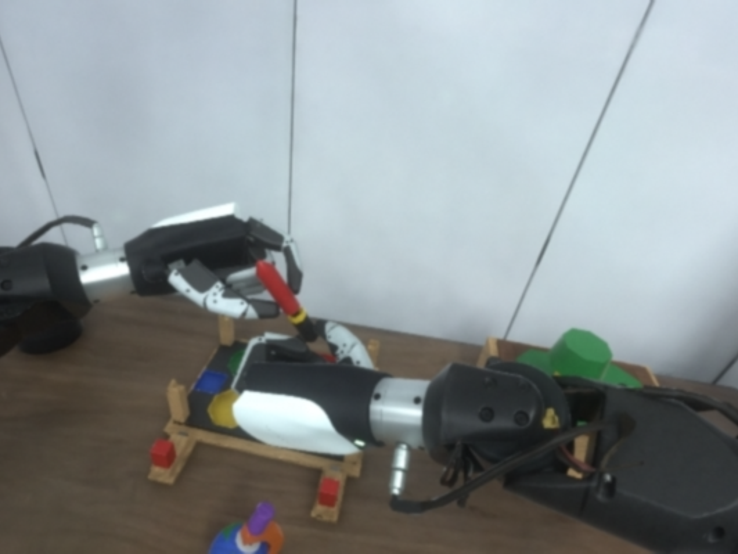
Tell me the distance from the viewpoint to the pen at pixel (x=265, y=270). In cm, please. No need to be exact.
Somewhere near 37 centimetres.

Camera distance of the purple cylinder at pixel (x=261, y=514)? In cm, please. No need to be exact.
That's 33 centimetres.

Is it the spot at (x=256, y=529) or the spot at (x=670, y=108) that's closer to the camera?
The closer one is the spot at (x=256, y=529).

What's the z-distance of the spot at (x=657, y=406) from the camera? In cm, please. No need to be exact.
About 23 centimetres.

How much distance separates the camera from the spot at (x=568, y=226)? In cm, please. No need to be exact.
Estimated at 62 centimetres.

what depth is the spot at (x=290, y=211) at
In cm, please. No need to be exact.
The camera is 67 centimetres from the spot at (x=290, y=211).

